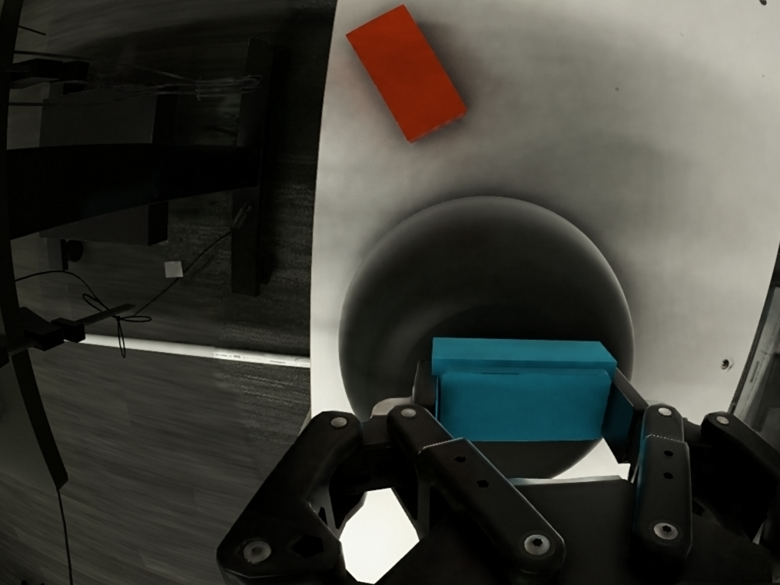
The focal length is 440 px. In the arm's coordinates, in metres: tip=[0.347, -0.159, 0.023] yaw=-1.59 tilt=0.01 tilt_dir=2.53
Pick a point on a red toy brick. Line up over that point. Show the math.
Red toy brick: pixel (407, 80)
Going straight down, the gripper lands at: (508, 359)
Offset right in the picture ≈ -0.048 m
Offset up in the picture ≈ 0.121 m
Picture right, in the arm's axes = (cos(yaw), sin(yaw)) = (cos(-1.59), sin(-1.59)) = (-0.019, -1.000)
Picture up, in the arm's axes = (-sin(yaw), cos(yaw)) = (1.000, -0.019)
Move = offset right · picture right + offset up · picture up = -0.048 · (-0.019, -1.000) + 0.121 · (1.000, -0.019) = (0.122, 0.046) m
Goal = tip + move = (0.347, -0.159) + (0.122, 0.046) = (0.469, -0.113) m
Distance to move = √(0.122² + 0.046²) = 0.130 m
Lined up before moving (within 0.02 m)? 0.130 ≥ 0.02, so no
